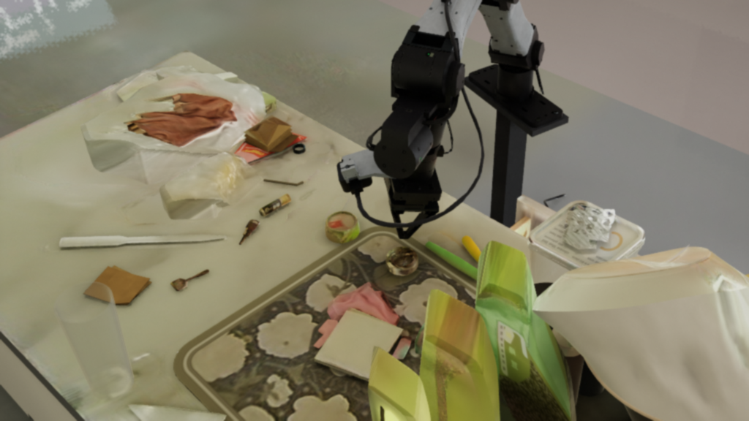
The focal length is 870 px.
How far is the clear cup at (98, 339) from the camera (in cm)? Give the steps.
Actual size ≈ 6.1 cm
Opposite edges: (73, 351), (122, 329)
Apparent size = √((122 − 73)² + (351 − 329)²) = 54 px
Depth = focal length × actual size ÷ apparent size = 870 × 6.1 ÷ 54 = 98.3 cm
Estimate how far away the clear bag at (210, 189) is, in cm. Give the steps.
Actual size ≈ 8.2 cm
Opposite edges: (196, 165), (222, 208)
Apparent size = √((222 − 196)² + (208 − 165)²) = 50 px
Depth = focal length × actual size ÷ apparent size = 870 × 8.2 ÷ 50 = 142.7 cm
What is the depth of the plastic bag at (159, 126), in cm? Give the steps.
Actual size ≈ 29.5 cm
Opposite edges: (91, 162), (243, 84)
Apparent size = √((243 − 91)² + (162 − 84)²) = 171 px
Depth = focal length × actual size ÷ apparent size = 870 × 29.5 ÷ 171 = 150.1 cm
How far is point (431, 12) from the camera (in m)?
1.108
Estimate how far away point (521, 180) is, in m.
1.703
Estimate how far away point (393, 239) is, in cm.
130.7
